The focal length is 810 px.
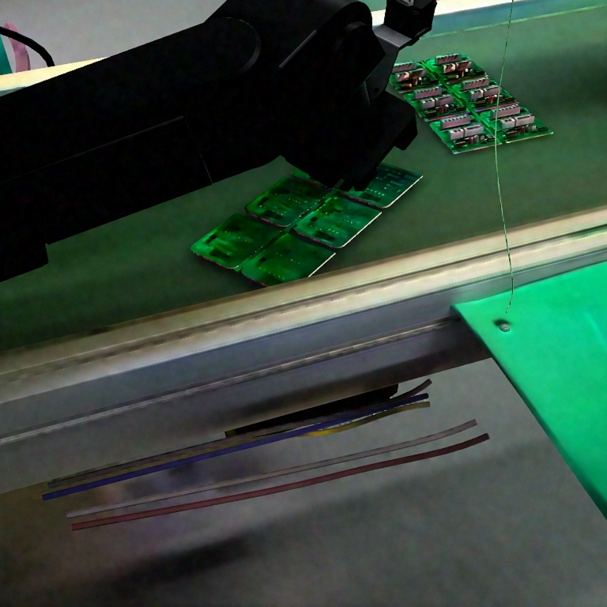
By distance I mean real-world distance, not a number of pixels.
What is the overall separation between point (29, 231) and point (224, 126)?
0.125 metres

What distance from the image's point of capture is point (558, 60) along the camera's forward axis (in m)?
0.897

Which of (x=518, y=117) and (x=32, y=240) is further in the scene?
(x=518, y=117)

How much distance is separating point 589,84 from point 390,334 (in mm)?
433

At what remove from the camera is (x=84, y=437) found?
1.821 ft

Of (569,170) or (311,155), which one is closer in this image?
(311,155)

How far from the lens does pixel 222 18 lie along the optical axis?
0.421 metres

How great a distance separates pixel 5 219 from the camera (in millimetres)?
417

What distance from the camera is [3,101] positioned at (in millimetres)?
418

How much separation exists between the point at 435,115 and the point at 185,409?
16.28 inches

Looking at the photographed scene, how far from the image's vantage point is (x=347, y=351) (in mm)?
581

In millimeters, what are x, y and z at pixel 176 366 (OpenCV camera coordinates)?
(-84, 42, 541)

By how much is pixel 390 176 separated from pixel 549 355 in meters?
0.241

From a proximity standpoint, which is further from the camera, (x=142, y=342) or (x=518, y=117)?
(x=518, y=117)

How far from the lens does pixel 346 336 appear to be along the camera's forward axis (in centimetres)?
57.4

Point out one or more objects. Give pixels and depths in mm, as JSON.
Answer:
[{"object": "green circuit board panel", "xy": [442, 71], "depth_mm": 882}]

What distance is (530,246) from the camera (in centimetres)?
61.4

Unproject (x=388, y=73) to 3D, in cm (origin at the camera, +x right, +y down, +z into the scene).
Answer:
(5.6, -15.1, 53.3)
